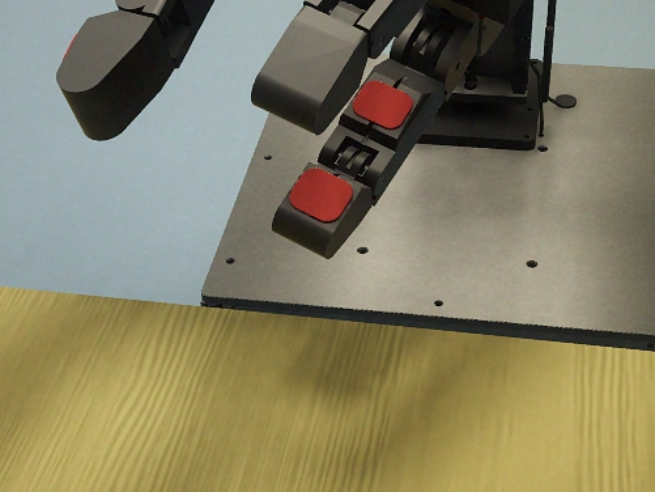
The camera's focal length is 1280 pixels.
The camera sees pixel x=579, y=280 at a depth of 1.37m.
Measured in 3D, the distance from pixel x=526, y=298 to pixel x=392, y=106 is 0.61m.
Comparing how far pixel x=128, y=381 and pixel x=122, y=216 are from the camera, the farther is pixel x=122, y=216.
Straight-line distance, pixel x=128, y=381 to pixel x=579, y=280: 0.68m.
